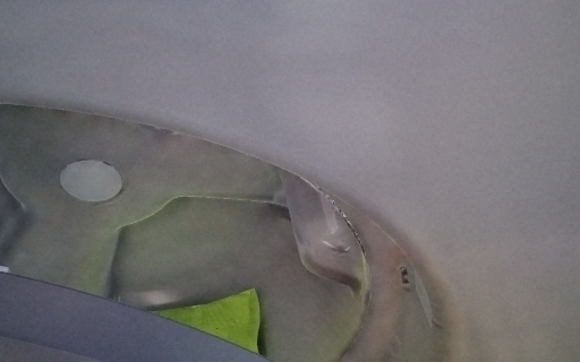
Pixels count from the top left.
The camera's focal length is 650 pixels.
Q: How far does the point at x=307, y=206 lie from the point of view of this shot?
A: Around 262 mm.
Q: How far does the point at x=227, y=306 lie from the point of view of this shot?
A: Around 341 mm.
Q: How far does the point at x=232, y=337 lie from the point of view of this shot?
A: Around 325 mm.
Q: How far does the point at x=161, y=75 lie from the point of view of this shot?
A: Around 119 mm.
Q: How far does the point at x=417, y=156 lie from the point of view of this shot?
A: Around 141 mm.
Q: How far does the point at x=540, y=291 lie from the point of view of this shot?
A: Around 187 mm.
